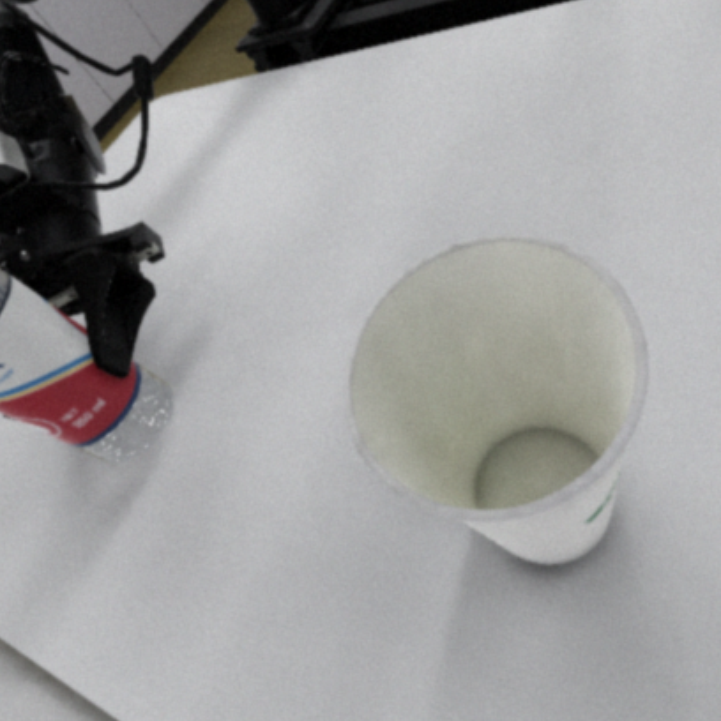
[request] Of the white paper cup @ (522, 380) and the surface at (179, 198), which lies nearer to the camera? Reply in plain English.
[reply] Looking at the white paper cup @ (522, 380) and the surface at (179, 198), the camera sits closer to the white paper cup @ (522, 380).
[request] please estimate depth for the surface at (80, 515)
Reply in plain English.
[reply] Looking through the camera, the surface at (80, 515) is about 345 mm away.
[request] Distance from the white paper cup @ (522, 380) to the surface at (80, 515)? Reply in plain English.
[reply] The estimated distance from the white paper cup @ (522, 380) to the surface at (80, 515) is 292 mm.
[request] Let me know the depth of the surface at (297, 80). Reply in plain English.
[reply] Looking through the camera, the surface at (297, 80) is about 576 mm away.
[request] Find the distance between the surface at (96, 598) and the camera. Reply in plain English.
[reply] In this image, the depth of the surface at (96, 598) is roughly 305 mm.
[request] Compute the depth of the surface at (209, 670) in camera coordinates. Reply in plain English.
[reply] The camera sees the surface at (209, 670) at a depth of 255 mm.
